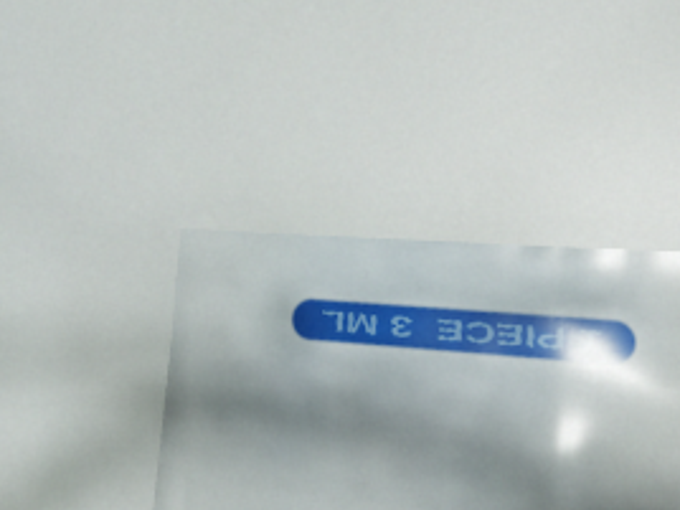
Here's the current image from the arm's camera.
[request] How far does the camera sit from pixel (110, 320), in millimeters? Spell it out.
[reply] One hundred twenty millimetres
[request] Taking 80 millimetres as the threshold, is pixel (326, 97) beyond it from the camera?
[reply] Yep
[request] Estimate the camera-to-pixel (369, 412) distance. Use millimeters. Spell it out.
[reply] One hundred nine millimetres
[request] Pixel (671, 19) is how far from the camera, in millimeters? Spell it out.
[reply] One hundred seven millimetres
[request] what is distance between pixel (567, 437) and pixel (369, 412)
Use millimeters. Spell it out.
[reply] Eighteen millimetres
